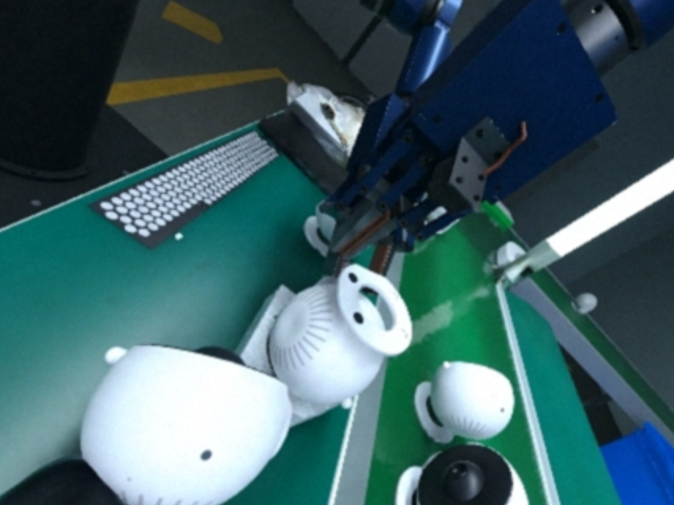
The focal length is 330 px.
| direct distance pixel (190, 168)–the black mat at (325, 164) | 30 cm |
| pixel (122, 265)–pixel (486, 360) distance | 67 cm |
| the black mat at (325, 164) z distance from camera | 69 cm |
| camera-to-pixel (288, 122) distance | 69 cm |
